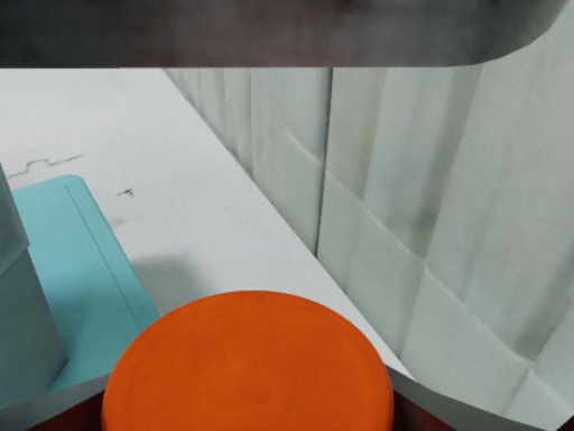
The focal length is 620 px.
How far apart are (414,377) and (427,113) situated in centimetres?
19.4

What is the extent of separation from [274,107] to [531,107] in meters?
0.27

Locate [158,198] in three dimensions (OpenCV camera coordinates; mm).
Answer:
(-118, -16, 569)

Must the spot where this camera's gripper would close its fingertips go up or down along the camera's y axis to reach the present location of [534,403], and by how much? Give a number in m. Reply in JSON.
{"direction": "down", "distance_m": 0.062}

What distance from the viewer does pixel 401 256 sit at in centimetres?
39.5

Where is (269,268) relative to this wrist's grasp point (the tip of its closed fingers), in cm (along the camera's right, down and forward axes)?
(-0.8, 0.7, 38.3)

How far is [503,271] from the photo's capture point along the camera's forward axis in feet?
1.03

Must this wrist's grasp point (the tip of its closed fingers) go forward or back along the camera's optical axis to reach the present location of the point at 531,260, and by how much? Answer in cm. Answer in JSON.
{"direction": "forward", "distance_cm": 17.3}

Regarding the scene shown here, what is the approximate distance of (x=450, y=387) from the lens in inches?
15.40

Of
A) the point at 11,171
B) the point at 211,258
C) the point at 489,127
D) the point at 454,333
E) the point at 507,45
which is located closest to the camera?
the point at 507,45

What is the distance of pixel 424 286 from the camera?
383mm

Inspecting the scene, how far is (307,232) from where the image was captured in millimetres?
516

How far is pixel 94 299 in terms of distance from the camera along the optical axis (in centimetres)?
34.2

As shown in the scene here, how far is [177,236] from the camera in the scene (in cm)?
53.1

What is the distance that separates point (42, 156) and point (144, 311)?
343 mm

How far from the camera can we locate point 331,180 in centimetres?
45.0

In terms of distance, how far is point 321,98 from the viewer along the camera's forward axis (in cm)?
42.9

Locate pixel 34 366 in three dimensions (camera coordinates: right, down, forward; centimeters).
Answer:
(-11.5, 6.9, 28.2)

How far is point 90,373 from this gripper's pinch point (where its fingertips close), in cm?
21.2

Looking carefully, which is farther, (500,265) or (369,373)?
(500,265)

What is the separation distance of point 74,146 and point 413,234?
1.294ft

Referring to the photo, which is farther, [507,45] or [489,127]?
[489,127]

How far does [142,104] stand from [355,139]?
36.2 cm

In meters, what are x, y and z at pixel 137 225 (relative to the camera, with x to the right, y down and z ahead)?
(-0.131, 0.008, 0.541)

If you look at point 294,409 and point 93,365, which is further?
point 93,365

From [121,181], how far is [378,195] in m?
0.29

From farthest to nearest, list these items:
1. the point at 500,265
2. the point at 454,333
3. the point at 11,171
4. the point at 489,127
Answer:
1. the point at 11,171
2. the point at 454,333
3. the point at 500,265
4. the point at 489,127
